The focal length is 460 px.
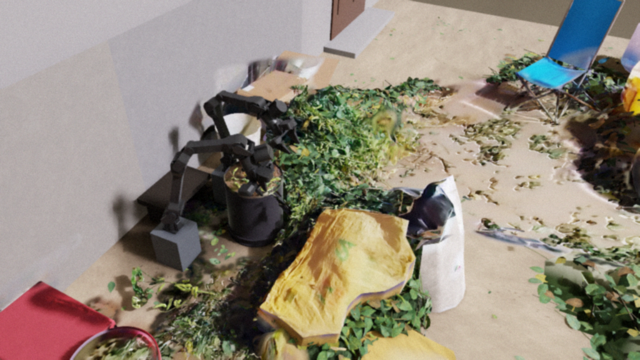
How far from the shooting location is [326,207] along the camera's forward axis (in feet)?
6.454

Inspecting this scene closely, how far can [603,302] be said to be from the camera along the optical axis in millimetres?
1937

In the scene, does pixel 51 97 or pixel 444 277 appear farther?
pixel 444 277

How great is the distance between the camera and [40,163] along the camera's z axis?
1.645 meters

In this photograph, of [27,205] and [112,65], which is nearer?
[27,205]

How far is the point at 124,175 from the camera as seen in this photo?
2075 mm

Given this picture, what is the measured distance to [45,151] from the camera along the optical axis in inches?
65.06

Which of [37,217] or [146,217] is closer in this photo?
[37,217]

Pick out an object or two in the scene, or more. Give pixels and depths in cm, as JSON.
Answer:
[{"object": "green soybean stalk", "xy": [139, 278], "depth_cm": 190.1}, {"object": "yellow sack", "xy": [380, 267], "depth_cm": 170.1}, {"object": "leafy foliage", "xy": [355, 192], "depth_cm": 209.1}]

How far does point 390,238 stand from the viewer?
1727 mm

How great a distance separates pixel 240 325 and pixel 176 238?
457 millimetres

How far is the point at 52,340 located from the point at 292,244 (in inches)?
37.68

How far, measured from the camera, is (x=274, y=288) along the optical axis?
1.746m

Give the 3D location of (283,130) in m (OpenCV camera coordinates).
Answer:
(-0.160, -0.217, 1.990)

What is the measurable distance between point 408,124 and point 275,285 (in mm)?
1680

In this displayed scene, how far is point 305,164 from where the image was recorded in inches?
93.00

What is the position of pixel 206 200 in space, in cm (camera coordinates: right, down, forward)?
(-59.7, 10.7, 240.0)

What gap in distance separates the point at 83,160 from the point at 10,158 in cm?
30.8
